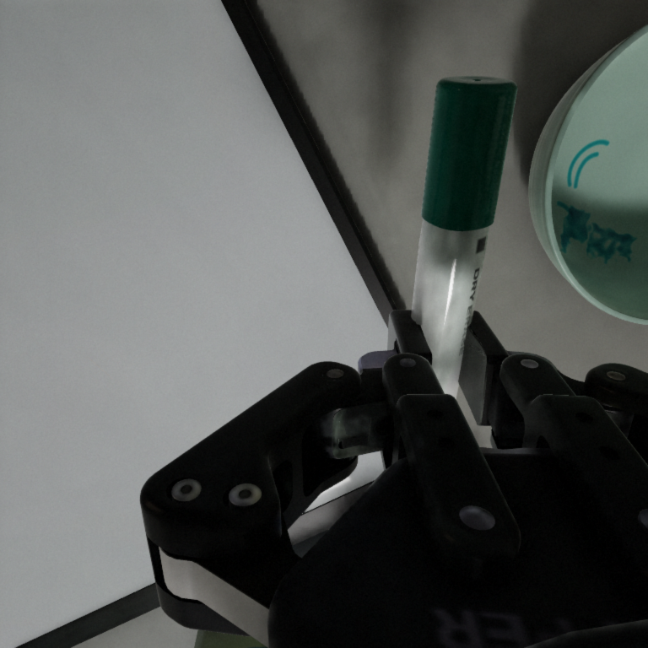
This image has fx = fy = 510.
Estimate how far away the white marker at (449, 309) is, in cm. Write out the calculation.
Physical size ≈ 1.8 cm
Opposite edges: (412, 304), (473, 313)
Size in the image = √((473 − 412)² + (313 − 304)²) = 62 px
Depth = focal length × physical size / size in the image = 510 × 1.8 / 62 = 14.8 cm
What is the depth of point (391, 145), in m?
0.300
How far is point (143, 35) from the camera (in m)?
0.261
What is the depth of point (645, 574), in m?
0.065
